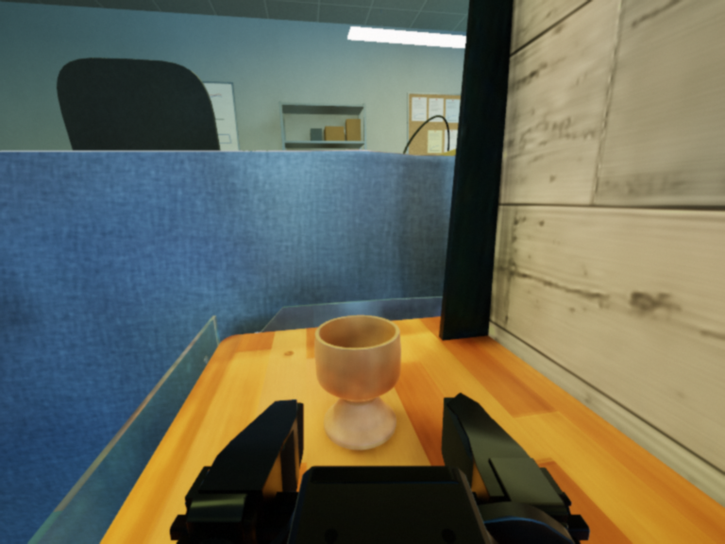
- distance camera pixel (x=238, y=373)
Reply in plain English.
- In camera coordinates, pixel (x=238, y=373) has a depth of 240 mm.
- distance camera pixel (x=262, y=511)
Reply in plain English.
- In camera coordinates, pixel (x=262, y=511) has a depth of 75 mm.
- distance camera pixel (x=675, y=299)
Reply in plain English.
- In camera coordinates, pixel (x=675, y=299) has a depth of 142 mm.
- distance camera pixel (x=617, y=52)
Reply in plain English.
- In camera coordinates, pixel (x=617, y=52) has a depth of 161 mm.
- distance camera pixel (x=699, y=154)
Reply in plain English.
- In camera coordinates, pixel (x=699, y=154) has a depth of 130 mm.
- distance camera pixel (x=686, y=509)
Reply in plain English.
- In camera coordinates, pixel (x=686, y=509) has a depth of 129 mm.
